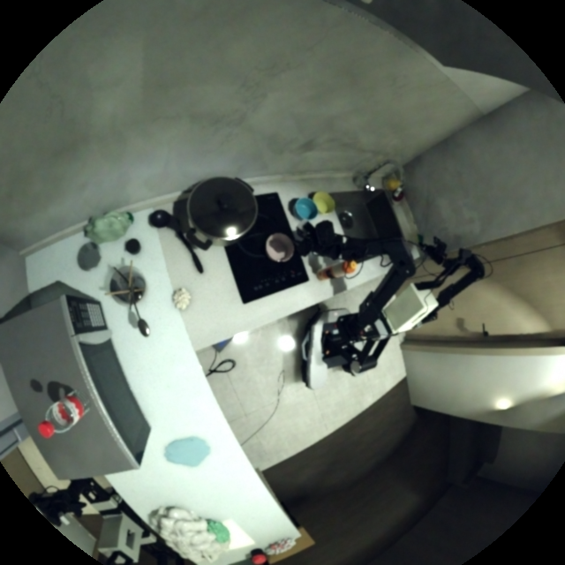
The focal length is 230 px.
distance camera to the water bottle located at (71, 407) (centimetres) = 29.4
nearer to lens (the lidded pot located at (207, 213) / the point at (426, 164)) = lidded pot located at (207, 213)
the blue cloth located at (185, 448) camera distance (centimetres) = 68.3
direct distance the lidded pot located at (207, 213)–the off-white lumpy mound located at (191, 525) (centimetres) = 129.4
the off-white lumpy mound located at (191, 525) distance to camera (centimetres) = 53.0
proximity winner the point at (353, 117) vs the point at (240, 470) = point at (353, 117)
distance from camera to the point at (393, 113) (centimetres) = 63.5
